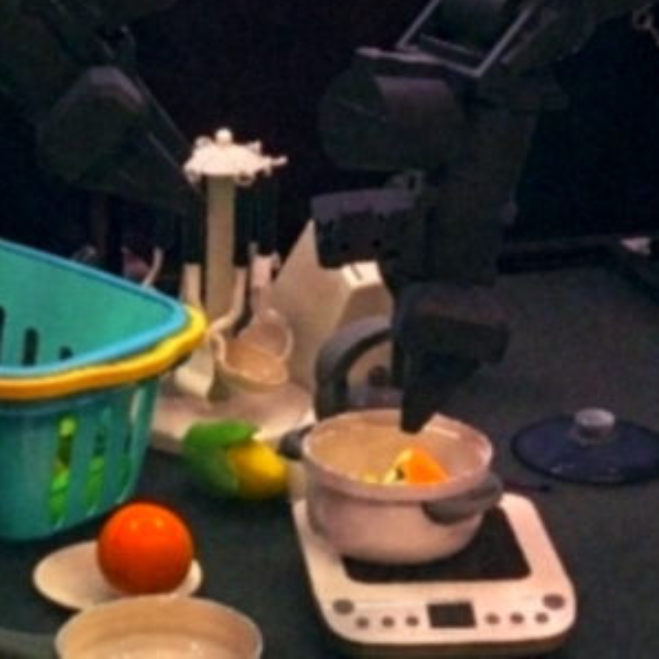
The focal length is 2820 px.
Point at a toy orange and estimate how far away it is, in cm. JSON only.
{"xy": [166, 567], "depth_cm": 167.0}
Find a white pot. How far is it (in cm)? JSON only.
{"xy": [415, 523], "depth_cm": 167.7}
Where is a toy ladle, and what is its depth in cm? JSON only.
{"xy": [241, 362], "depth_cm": 196.1}
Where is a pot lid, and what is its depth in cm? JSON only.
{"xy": [587, 448], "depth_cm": 193.8}
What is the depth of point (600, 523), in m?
1.85
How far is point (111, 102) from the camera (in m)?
1.47
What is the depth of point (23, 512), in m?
1.75
